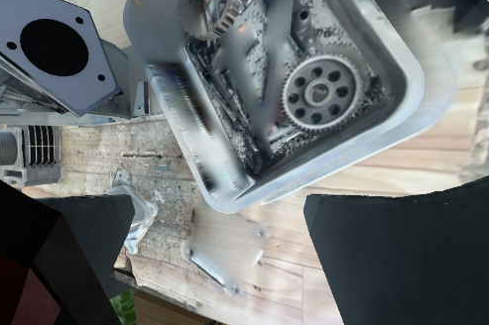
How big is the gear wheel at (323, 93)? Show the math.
Actual size ≈ 7.1 cm
Edge pixels: (280, 93), (363, 93)
Size in pixels = 363 - 280 = 83 px
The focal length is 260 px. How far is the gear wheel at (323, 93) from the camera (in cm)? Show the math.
Depth = focal length × actual size / size in pixels = 260 × 7.1 / 83 = 22.2 cm
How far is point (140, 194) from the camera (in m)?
0.386
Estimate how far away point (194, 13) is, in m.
0.299
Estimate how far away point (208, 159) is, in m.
0.284
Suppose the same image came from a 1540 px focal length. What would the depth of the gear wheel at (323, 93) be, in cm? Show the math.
Depth = focal length × actual size / size in pixels = 1540 × 7.1 / 83 = 131.7 cm
